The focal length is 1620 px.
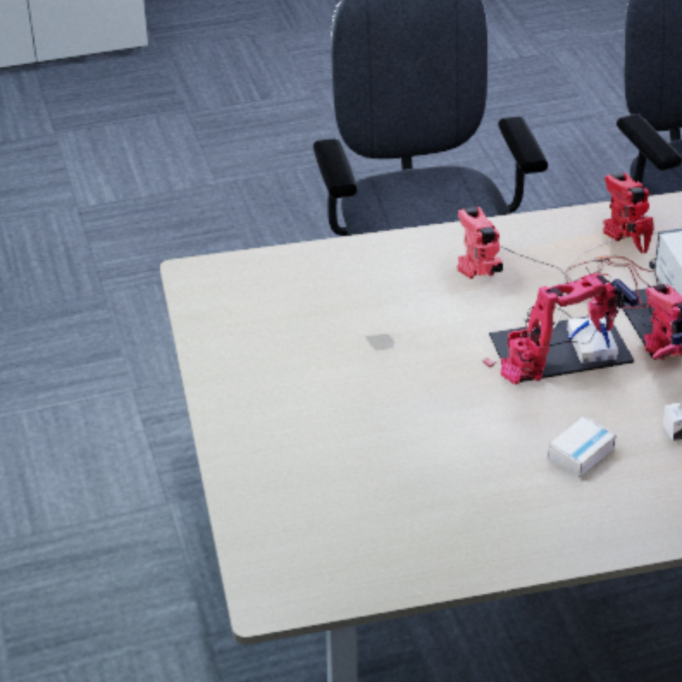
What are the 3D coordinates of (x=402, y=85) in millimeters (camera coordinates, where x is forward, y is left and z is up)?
(4879, -185, 775)

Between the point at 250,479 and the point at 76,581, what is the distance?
98.2 centimetres

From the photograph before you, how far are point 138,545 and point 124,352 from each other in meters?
0.831

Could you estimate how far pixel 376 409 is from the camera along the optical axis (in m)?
3.883

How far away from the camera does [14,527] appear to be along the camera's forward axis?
463.0 cm

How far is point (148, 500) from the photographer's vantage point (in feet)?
15.429

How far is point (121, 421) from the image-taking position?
4955mm

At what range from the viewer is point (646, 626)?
14.184ft

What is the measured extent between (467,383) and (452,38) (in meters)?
1.345

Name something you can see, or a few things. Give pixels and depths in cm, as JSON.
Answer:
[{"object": "blue striped box", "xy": [579, 457], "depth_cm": 368.6}]

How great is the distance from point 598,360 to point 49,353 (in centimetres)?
197.4

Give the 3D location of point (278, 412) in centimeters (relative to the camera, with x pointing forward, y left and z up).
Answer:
(387.9, 14.9, -17.0)

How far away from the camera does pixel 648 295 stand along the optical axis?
3.994m

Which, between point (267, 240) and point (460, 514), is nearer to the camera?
point (460, 514)

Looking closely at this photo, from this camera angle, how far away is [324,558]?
3.526 m

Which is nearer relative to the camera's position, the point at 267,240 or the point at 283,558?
the point at 283,558

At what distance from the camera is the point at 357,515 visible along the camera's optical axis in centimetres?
362.1

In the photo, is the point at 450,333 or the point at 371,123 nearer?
the point at 450,333
